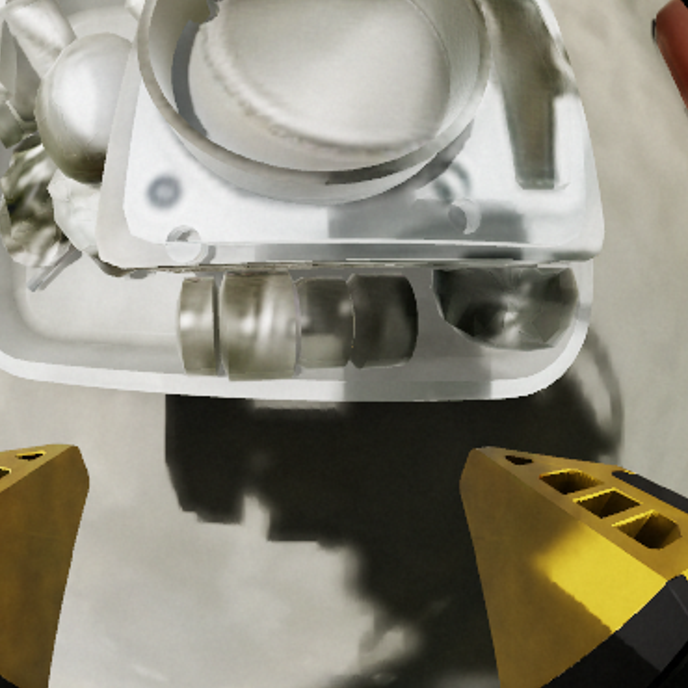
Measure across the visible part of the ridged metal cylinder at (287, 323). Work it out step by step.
True size ≈ 7.6 cm
Edge pixels: (175, 328), (418, 319)
Size in the image = sqrt((418 - 175)^2 + (328 - 319)^2) = 243 px
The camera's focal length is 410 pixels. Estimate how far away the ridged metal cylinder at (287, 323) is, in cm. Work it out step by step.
Depth = focal length * true size / size in the image = 410 * 7.6 / 243 = 12.8 cm
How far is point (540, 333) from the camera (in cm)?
13.0
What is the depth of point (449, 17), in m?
0.07
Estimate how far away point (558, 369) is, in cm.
13.8
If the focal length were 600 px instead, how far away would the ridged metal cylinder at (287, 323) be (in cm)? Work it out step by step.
Depth = focal length * true size / size in the image = 600 * 7.6 / 243 = 18.8 cm
